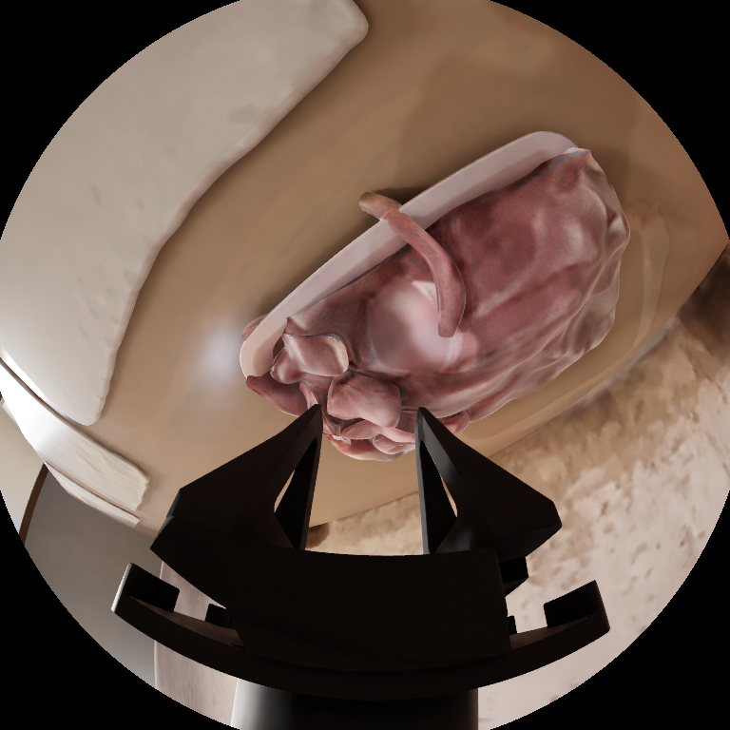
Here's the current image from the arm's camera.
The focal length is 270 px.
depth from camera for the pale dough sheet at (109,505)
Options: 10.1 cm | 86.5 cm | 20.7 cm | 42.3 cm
42.3 cm
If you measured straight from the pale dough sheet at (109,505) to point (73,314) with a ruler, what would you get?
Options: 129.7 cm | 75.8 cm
75.8 cm
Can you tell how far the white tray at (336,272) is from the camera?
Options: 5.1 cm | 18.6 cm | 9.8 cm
9.8 cm
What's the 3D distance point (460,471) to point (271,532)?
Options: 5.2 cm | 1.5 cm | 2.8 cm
5.2 cm
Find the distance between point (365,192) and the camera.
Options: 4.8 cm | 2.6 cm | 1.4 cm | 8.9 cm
8.9 cm
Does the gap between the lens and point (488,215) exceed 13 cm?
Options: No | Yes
No
